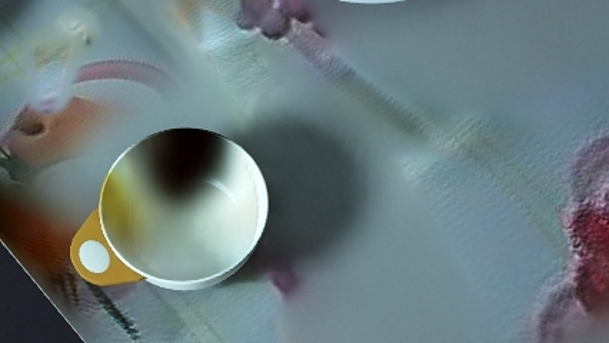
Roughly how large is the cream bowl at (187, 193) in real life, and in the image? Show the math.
Actual size ≈ 10.8 cm
Edge pixels: (104, 181), (248, 257)
Apparent size = √((248 − 104)² + (257 − 181)²) = 163 px
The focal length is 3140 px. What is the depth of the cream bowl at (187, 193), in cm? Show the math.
Depth = focal length × actual size / apparent size = 3140 × 10.8 / 163 = 208.0 cm
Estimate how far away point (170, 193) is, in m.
2.049
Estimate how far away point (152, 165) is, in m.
2.041
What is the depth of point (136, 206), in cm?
204.3
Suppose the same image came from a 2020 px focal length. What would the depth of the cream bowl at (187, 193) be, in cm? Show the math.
Depth = focal length × actual size / apparent size = 2020 × 10.8 / 163 = 133.8 cm
